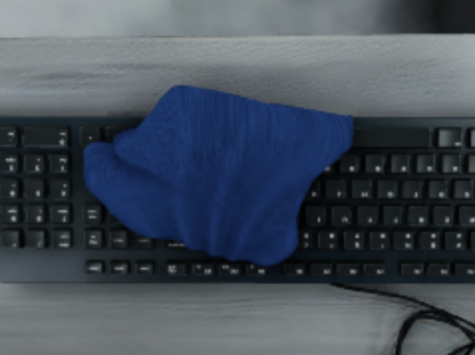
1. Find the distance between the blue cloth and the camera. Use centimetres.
Around 27.5 cm.
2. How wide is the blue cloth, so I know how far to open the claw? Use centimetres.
Around 16.0 cm.
